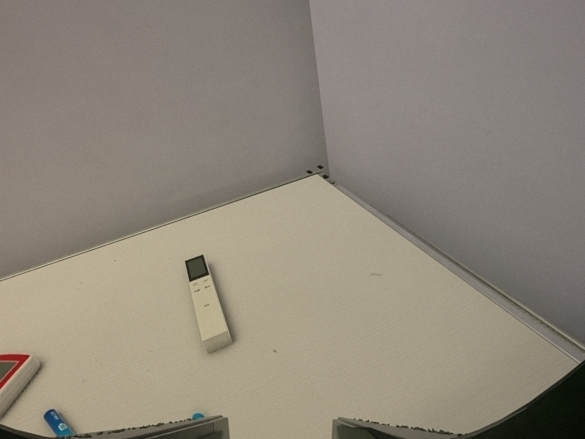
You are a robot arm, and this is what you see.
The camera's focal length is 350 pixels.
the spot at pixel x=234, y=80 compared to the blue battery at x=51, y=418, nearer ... blue battery at x=51, y=418
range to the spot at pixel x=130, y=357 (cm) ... 37.8
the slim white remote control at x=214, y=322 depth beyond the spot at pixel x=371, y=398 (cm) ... 7.4
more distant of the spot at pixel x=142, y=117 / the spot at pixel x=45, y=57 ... spot at pixel x=142, y=117
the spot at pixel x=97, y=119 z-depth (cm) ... 54.0
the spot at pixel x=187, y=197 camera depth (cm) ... 65.1
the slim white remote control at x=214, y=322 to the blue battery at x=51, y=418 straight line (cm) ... 16.4
